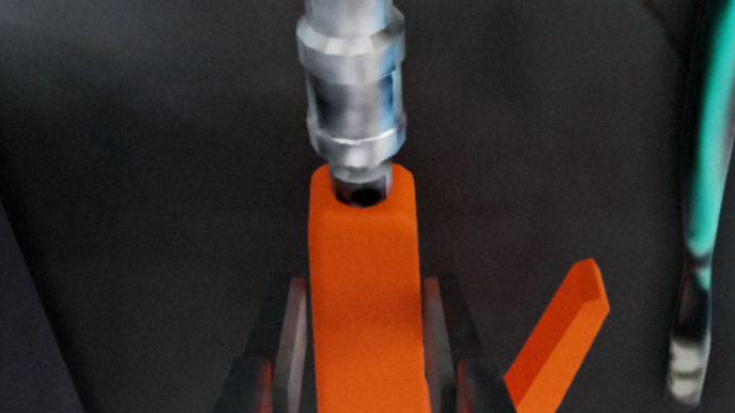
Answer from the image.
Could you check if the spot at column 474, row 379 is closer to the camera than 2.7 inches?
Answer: No.
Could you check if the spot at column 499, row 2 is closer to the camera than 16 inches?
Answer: Yes.
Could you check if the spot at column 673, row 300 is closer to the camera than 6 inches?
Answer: No.
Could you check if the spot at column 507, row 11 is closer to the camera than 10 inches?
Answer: Yes.
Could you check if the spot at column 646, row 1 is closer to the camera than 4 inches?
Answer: No.
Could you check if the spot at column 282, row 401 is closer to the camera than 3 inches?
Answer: No.
